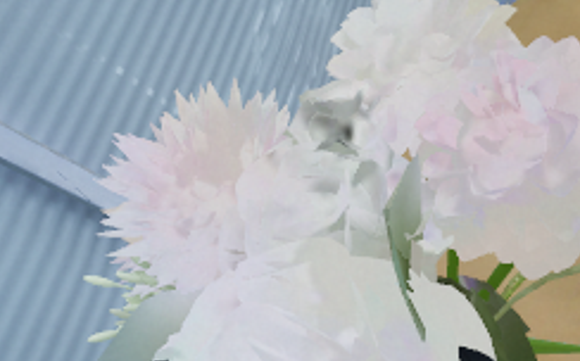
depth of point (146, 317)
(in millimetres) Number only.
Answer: 128
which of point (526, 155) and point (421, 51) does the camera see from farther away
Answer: point (421, 51)
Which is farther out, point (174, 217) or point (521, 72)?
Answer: point (174, 217)
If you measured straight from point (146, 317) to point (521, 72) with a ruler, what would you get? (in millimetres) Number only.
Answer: 104
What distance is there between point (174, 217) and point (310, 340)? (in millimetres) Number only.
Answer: 59
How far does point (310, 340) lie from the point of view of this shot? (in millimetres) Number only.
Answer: 84
